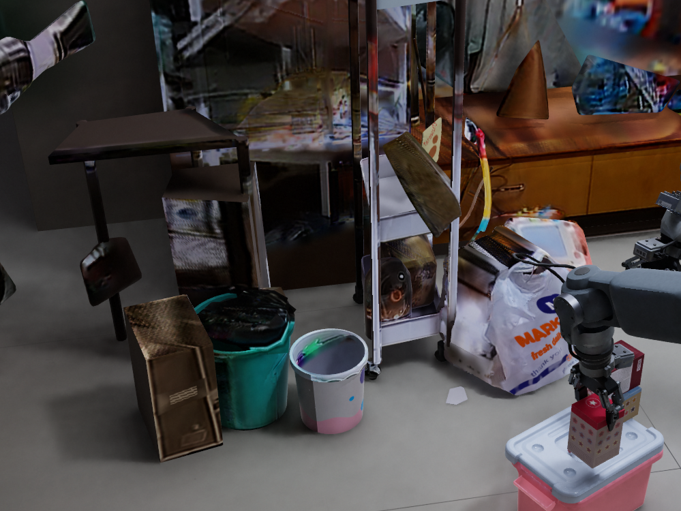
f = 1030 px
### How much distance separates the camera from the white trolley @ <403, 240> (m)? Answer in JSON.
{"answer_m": 2.63}

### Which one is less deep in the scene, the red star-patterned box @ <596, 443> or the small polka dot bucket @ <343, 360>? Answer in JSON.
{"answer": "red star-patterned box"}

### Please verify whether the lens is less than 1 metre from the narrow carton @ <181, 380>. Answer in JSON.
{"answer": false}

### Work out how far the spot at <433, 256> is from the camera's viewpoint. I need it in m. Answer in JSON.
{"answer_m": 2.56}

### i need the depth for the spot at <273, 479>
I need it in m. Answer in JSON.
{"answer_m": 2.24}

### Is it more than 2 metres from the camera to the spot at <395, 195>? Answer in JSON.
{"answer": true}

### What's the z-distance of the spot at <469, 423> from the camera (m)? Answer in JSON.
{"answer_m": 2.38}

